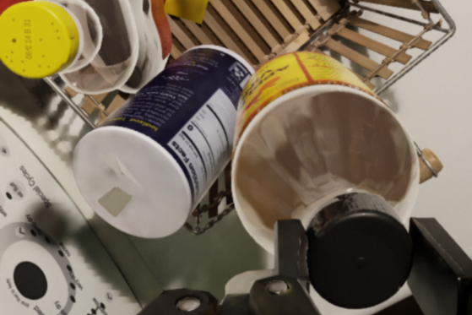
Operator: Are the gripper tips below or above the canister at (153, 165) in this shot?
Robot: below
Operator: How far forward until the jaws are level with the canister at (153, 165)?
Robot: approximately 18.3 cm
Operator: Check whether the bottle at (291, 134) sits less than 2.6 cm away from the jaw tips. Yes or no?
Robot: no
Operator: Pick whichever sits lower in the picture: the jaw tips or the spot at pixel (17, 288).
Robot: the spot at pixel (17, 288)
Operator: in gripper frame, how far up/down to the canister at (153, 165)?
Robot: down: 3.1 cm
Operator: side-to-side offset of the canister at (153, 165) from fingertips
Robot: left: 8.9 cm
